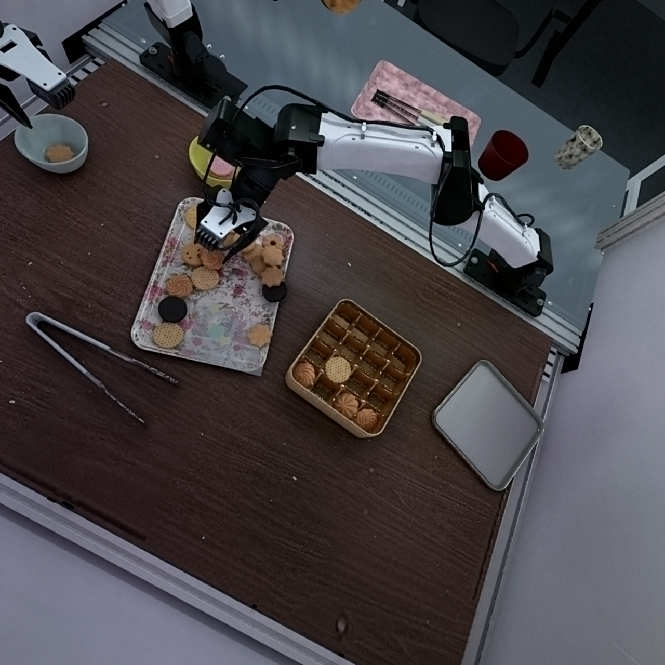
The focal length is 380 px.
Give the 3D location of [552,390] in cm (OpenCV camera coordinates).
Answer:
(48.8, 12.9, 84.4)

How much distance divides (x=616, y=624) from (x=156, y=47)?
1.261 metres

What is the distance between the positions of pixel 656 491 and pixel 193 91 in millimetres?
1070

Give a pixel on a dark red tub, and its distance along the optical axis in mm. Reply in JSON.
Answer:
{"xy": [513, 154], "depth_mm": 951}

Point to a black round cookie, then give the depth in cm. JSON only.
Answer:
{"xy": [168, 313], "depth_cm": 63.1}

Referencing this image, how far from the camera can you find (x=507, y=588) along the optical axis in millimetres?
676

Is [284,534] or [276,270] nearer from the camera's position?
[284,534]

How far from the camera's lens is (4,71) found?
50.4 cm

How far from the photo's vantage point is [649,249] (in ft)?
2.750

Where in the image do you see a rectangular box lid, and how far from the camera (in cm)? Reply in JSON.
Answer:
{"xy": [491, 428], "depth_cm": 73.5}

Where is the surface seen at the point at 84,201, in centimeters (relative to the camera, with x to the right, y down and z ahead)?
(-43.6, -23.1, 66.8)

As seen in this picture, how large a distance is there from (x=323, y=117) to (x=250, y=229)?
7.33 inches

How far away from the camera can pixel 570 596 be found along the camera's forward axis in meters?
0.571

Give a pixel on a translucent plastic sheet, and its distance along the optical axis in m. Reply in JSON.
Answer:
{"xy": [233, 354], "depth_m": 0.640}

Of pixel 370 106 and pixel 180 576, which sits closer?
pixel 180 576

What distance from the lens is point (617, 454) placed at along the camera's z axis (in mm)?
632

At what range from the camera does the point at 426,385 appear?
0.731 m

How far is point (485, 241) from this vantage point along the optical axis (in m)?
0.672

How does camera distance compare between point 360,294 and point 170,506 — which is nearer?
point 170,506

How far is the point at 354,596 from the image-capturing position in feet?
1.918

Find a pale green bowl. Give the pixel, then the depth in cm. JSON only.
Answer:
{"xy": [33, 150], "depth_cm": 65.5}

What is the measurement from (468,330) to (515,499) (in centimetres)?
34.0

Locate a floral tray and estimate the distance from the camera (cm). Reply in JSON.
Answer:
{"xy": [243, 287], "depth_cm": 69.2}
